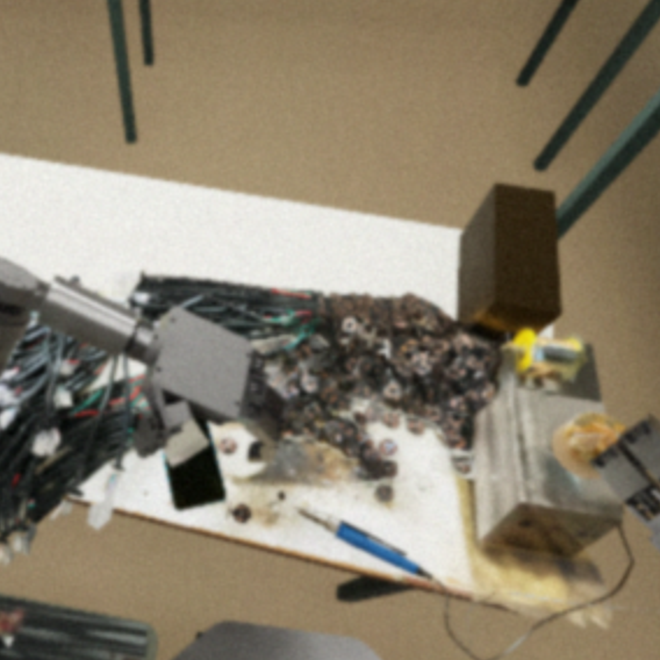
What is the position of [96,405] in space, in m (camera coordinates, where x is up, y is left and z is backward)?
(-0.115, 0.349, -0.718)

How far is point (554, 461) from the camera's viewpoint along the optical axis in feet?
2.367

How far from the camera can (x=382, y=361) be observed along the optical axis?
83.5cm

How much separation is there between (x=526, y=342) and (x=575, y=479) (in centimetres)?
17.1

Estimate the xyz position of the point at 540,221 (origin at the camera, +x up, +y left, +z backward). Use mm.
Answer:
(140, -266, -912)

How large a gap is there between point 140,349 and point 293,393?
0.318 metres

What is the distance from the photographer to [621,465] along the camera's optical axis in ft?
1.774

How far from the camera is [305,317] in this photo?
2.878 feet

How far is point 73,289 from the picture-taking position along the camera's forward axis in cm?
46.4

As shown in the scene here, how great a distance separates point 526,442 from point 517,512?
84 millimetres

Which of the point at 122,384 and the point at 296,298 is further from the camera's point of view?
the point at 296,298

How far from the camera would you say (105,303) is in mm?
482

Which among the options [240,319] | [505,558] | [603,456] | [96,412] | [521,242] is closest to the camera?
[603,456]

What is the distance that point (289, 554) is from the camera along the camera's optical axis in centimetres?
69.3

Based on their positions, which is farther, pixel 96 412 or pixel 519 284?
pixel 519 284

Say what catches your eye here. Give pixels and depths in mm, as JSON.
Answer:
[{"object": "dark brown box", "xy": [491, 287], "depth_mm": 842}, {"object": "grey metal box", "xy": [556, 498], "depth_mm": 696}]

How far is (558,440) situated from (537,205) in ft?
1.216

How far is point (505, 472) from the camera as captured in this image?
72.5cm
